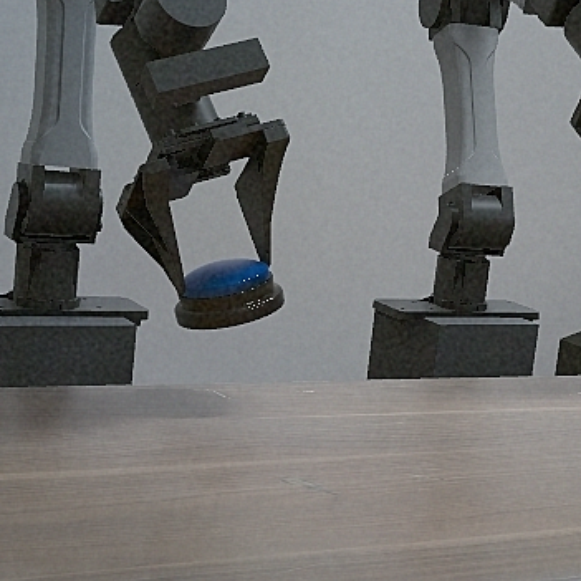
**Question:** How wide do my fingers need to spread to hold the blue button located at <237, 292>? A rough figure will do.
**Answer:** About 8 centimeters.

**Question:** How far does the camera sit from the blue button located at <237, 292>? A rough figure will do.
**Answer:** Estimated at 117 centimeters.

